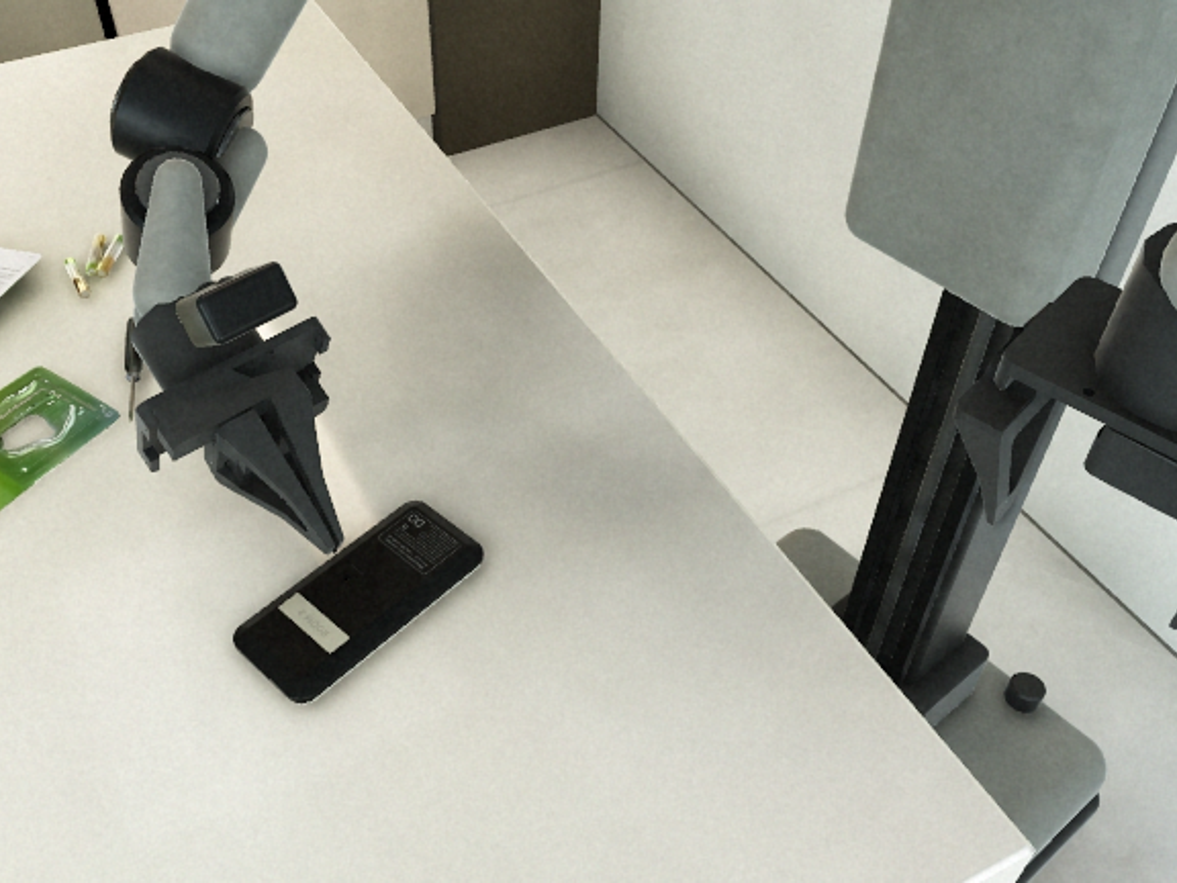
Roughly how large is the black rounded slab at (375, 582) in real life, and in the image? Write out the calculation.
Real size ≈ 12.6 cm
Opposite edges: (262, 674), (451, 522)
Size in pixels = √((451 − 262)² + (674 − 522)²) = 243 px
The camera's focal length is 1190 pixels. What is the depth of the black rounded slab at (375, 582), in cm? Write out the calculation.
Depth = focal length × real size ÷ size in pixels = 1190 × 12.6 ÷ 243 = 61.7 cm
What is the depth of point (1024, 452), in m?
0.48
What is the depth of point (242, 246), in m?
0.83
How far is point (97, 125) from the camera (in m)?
0.95
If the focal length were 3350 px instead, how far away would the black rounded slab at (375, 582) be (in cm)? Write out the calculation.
Depth = focal length × real size ÷ size in pixels = 3350 × 12.6 ÷ 243 = 173.7 cm
